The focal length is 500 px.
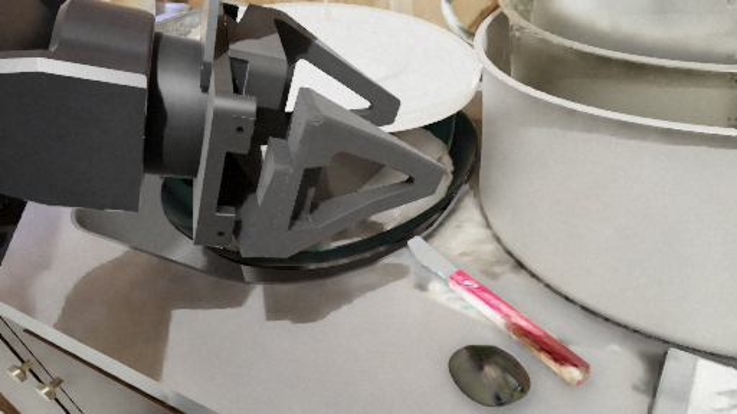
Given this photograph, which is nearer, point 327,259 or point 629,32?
point 629,32

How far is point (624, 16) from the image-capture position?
0.910ft

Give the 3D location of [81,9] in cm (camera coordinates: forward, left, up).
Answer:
(17.0, 9.7, 6.7)

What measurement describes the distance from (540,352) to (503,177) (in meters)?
0.13

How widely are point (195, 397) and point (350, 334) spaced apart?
11.1cm

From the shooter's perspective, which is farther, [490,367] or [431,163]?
[490,367]

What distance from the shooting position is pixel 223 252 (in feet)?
1.48

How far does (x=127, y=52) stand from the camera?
0.550ft

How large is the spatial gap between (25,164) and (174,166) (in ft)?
0.16

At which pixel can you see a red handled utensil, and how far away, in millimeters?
[471, 292], 357 millimeters

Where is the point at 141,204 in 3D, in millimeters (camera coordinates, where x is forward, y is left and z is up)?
(646, 292, 3)

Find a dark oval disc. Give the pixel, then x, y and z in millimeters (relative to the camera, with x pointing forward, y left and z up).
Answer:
[487,378], at (303, -72, -104)

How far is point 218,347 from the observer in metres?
0.37

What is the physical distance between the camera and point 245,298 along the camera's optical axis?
40.3cm

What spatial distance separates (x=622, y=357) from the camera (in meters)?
0.31

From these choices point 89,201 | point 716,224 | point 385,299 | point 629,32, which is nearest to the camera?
point 89,201

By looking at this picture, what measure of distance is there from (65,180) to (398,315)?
24.7 cm

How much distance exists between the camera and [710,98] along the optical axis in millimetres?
260

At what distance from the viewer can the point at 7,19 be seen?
170 millimetres
